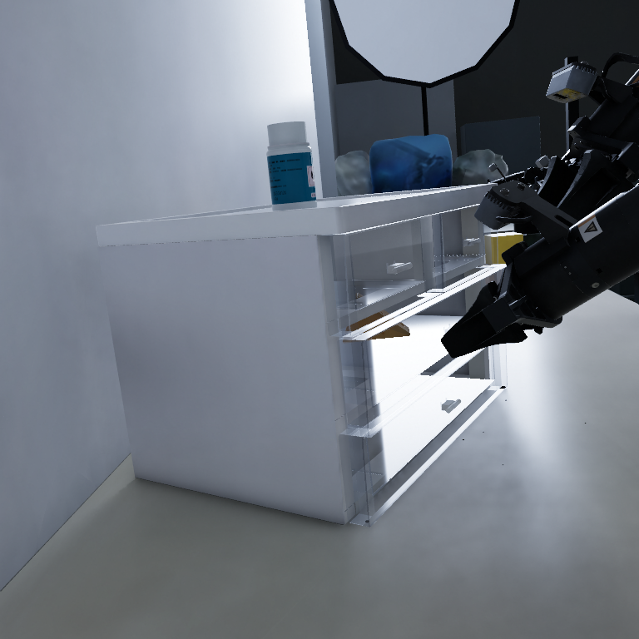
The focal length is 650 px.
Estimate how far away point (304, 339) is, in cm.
46.7
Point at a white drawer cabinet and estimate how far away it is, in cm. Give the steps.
Pixel: (240, 409)
Endpoints: (296, 208), (328, 521)
Size in the image = sqrt((328 - 296)^2 + (521 - 208)^2) = 315 px
Actual size: about 23.4 cm
Depth = focal length * actual size / size in the image = 650 * 23.4 / 315 = 48.3 cm
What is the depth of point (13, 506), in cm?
46.6
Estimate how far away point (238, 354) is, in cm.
50.4
